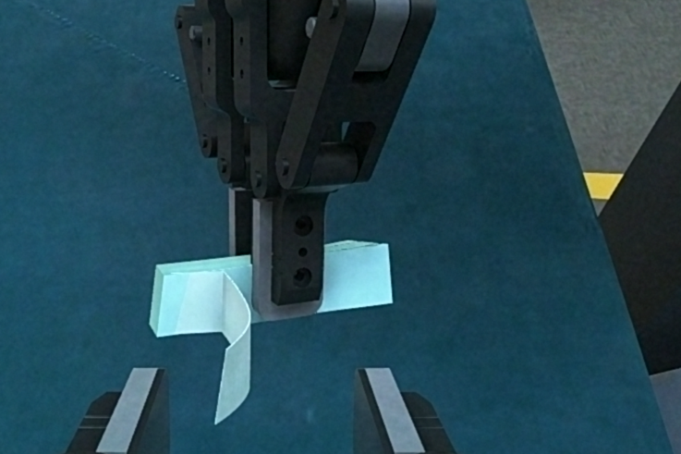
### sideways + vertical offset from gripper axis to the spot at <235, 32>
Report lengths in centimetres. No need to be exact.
About 1 cm to the left and 8 cm up.

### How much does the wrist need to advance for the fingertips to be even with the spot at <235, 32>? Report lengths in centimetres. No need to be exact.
That'd be 8 cm.

